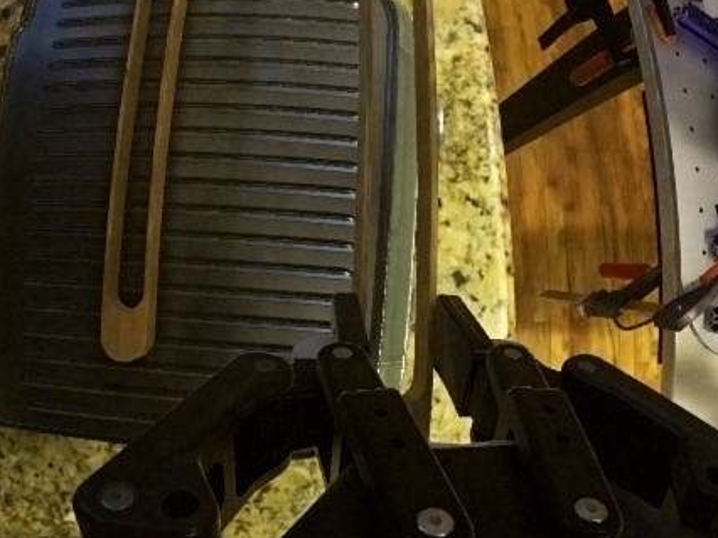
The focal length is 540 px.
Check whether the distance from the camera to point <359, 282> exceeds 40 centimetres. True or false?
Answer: false
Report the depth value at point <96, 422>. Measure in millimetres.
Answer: roughly 266 millimetres
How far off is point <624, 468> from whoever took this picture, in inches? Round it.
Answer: roughly 4 inches
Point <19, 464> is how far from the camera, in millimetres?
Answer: roughly 333 millimetres
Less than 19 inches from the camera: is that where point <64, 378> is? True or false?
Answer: true
